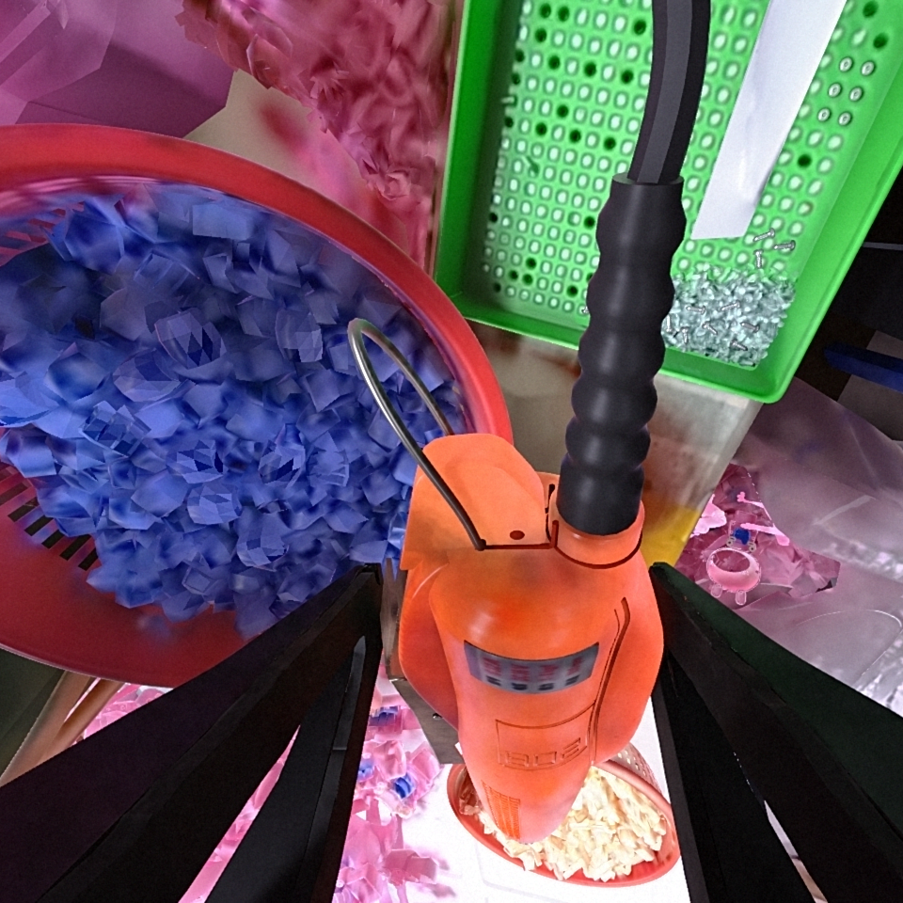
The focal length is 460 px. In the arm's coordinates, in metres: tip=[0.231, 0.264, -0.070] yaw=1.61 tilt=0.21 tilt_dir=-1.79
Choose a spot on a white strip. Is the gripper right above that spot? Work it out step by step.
White strip: at (796, 26)
Going straight down, the gripper lands at: (517, 567)
Offset right in the image ≈ 0.066 m
Offset up in the image ≈ 0.126 m
Image right, in the arm's axes = (cos(yaw), sin(yaw)) = (cos(1.61), sin(1.61)) = (-0.039, 0.999)
Image up, in the arm's axes = (-sin(yaw), cos(yaw)) = (-0.999, -0.039)
Move = offset right · image right + offset up · image up = 0.066 · (-0.039, 0.999) + 0.126 · (-0.999, -0.039) = (-0.128, 0.061) m
Goal = tip + move = (0.231, 0.264) + (-0.128, 0.061) = (0.103, 0.325) m
Length of the move = √((-0.128)² + 0.061²) = 0.142 m
Lined up (within 0.02 m)? 0.142 ≥ 0.02, so no
